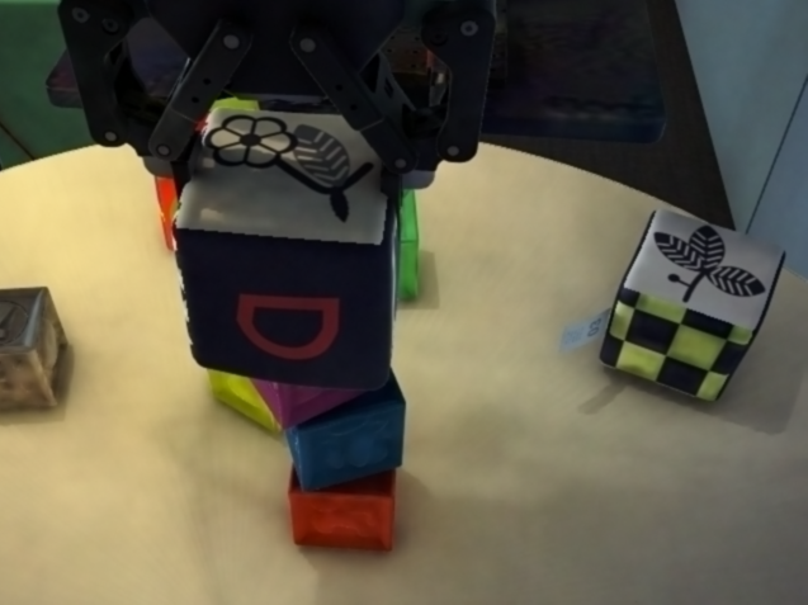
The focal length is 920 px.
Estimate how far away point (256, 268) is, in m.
0.34
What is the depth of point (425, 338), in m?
0.62
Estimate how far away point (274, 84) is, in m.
0.31
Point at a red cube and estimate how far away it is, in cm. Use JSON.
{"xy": [360, 513], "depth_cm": 48.9}
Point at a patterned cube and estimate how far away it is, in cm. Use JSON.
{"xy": [705, 334], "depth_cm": 52.5}
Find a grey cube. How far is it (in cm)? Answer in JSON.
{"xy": [9, 351], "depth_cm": 54.9}
